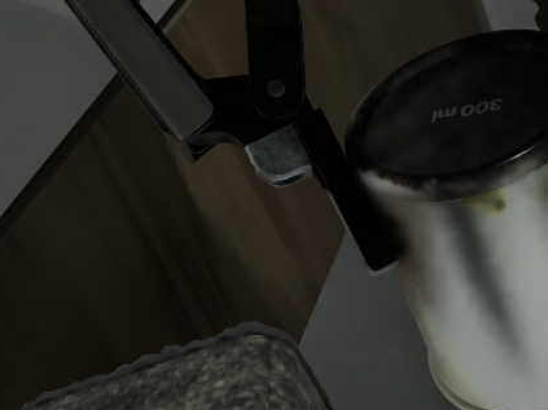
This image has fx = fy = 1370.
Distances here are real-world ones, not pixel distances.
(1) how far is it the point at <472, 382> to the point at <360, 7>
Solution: 747 mm
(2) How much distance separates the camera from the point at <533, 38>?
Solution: 306 mm
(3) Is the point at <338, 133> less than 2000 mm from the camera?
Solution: yes
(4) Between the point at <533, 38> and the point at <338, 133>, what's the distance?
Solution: 705 mm
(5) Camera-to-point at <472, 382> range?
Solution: 315 mm
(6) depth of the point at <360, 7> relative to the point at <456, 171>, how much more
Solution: 759 mm
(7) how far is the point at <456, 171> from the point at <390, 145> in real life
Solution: 24 mm
